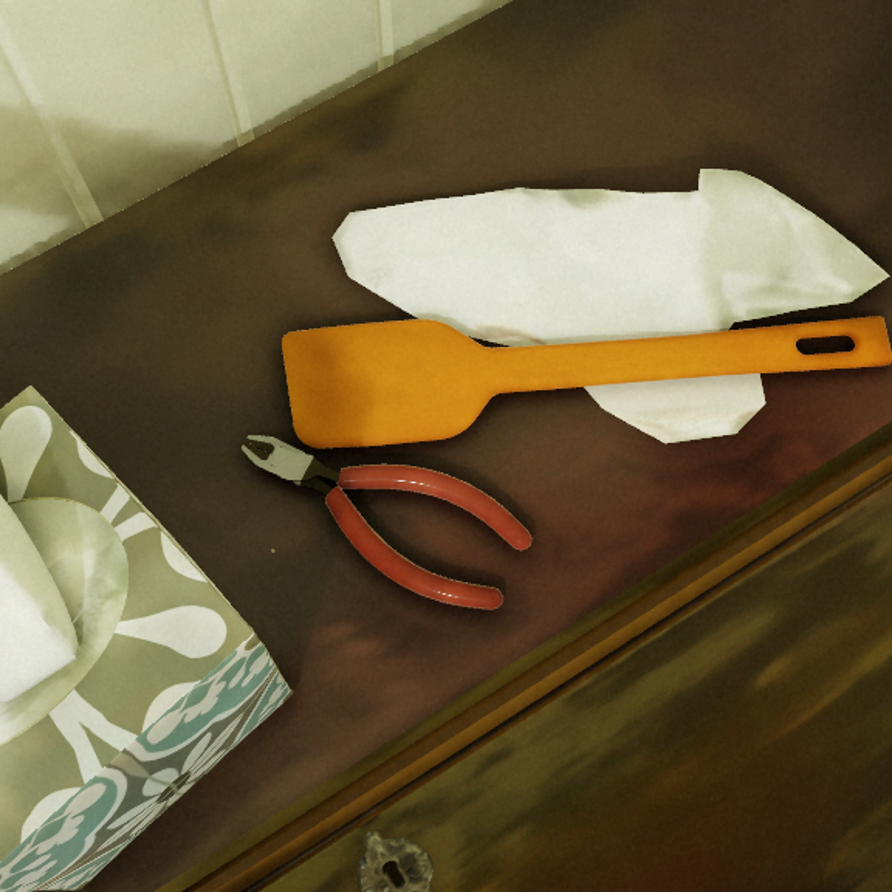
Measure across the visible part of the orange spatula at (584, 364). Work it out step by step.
Physical size ≈ 25.8 cm
Edge pixels: (288, 392), (887, 337)
Size in pixels = sqrt((887 - 288)^2 + (392 - 337)^2) = 602 px
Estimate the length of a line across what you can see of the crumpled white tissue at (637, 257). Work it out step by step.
Physical size ≈ 21.0 cm
Edge pixels: (364, 285), (843, 236)
Size in pixels = sqrt((843 - 364)^2 + (285 - 236)^2) = 481 px
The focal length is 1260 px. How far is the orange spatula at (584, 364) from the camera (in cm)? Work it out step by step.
Distance = focal length * physical size / size in pixels = 1260 * 25.8 / 602 = 54.0 cm
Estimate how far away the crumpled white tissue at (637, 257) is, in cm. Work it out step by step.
Distance = focal length * physical size / size in pixels = 1260 * 21.0 / 481 = 55.0 cm
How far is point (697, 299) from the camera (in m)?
0.548
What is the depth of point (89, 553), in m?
0.386
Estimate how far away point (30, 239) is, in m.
0.594
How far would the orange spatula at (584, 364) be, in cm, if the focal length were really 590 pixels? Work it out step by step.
Distance = focal length * physical size / size in pixels = 590 * 25.8 / 602 = 25.3 cm
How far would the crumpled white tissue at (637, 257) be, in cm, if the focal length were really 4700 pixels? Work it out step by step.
Distance = focal length * physical size / size in pixels = 4700 * 21.0 / 481 = 205.2 cm
